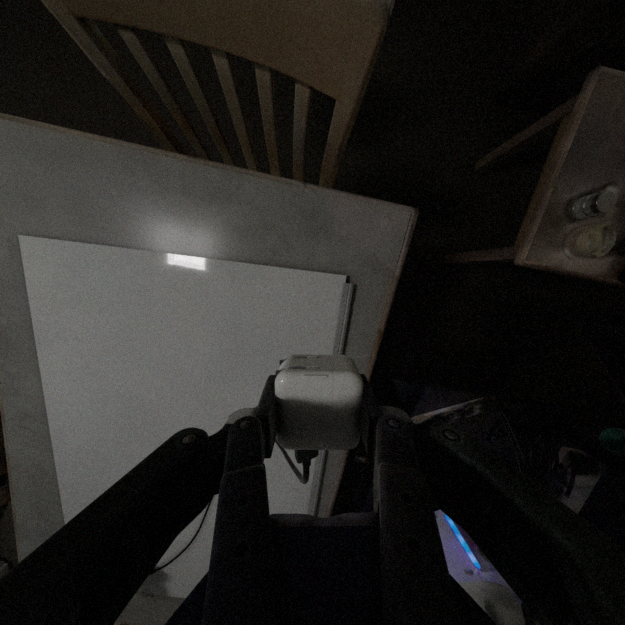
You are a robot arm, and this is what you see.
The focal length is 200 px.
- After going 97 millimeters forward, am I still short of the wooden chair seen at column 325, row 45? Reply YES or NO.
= YES
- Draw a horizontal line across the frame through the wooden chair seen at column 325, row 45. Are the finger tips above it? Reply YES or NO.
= NO
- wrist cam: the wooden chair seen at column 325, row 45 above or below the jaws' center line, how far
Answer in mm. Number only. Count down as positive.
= -326
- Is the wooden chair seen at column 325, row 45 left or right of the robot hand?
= right
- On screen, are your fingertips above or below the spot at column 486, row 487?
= above
